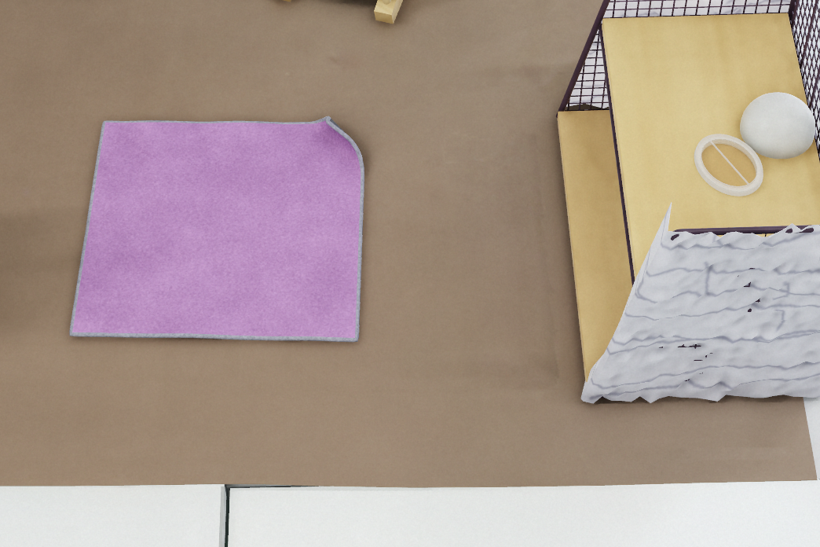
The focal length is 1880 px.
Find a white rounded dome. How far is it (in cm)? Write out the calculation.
Location: (774, 126)
Endpoints: (740, 125), (815, 125)
Apparent span = 815 − 740 = 75 px
Actual span ≈ 6.0 cm
Depth = focal length × actual span ÷ apparent span = 1880 × 6.0 ÷ 75 = 150.4 cm
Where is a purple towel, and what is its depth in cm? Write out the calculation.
Location: (205, 195)
Endpoints: (86, 224), (362, 229)
Apparent span = √((362 − 86)² + (229 − 224)²) = 276 px
Actual span ≈ 24.4 cm
Depth = focal length × actual span ÷ apparent span = 1880 × 24.4 ÷ 276 = 166.2 cm
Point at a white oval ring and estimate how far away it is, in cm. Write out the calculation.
Location: (722, 167)
Endpoints: (696, 145), (760, 184)
Apparent span = √((760 − 696)² + (184 − 145)²) = 75 px
Actual span ≈ 6.1 cm
Depth = focal length × actual span ÷ apparent span = 1880 × 6.1 ÷ 75 = 152.9 cm
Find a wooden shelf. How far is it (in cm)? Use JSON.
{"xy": [692, 45], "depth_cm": 159.2}
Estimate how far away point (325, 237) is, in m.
1.647
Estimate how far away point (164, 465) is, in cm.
150.5
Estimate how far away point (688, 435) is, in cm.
152.3
